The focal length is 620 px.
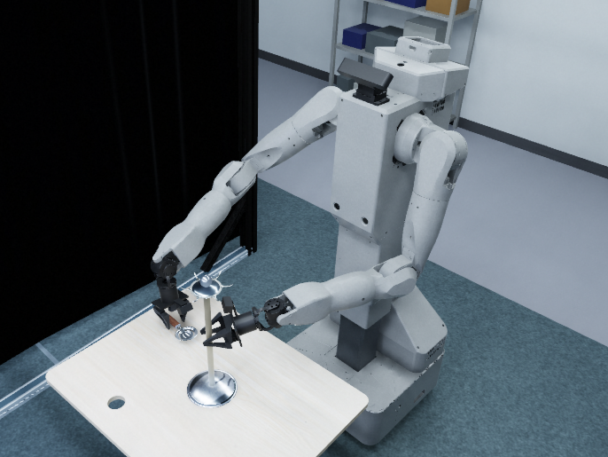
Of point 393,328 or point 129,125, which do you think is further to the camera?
point 129,125

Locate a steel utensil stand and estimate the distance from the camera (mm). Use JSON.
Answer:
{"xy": [208, 395], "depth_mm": 1829}

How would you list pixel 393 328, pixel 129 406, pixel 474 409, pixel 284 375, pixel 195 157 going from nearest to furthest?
pixel 129 406 → pixel 284 375 → pixel 393 328 → pixel 474 409 → pixel 195 157

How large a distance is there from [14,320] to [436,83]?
1970 mm

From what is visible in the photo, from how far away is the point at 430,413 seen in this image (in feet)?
8.601

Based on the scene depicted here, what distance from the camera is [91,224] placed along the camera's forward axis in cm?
276.8

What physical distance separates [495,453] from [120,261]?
6.120ft

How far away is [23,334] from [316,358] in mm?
1274

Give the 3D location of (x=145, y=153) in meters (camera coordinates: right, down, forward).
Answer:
(-0.713, -0.340, 2.816)

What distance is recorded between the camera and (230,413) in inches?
70.71

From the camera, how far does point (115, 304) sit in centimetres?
309.5

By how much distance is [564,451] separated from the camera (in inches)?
98.08

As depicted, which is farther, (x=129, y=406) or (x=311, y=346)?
(x=311, y=346)

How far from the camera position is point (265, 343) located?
2.037 meters

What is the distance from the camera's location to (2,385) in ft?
8.667

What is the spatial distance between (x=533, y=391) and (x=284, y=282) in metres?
1.325

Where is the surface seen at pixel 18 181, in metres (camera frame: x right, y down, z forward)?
(-1.111, -0.183, 2.435)

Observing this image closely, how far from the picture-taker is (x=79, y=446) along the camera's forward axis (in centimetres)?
241.0
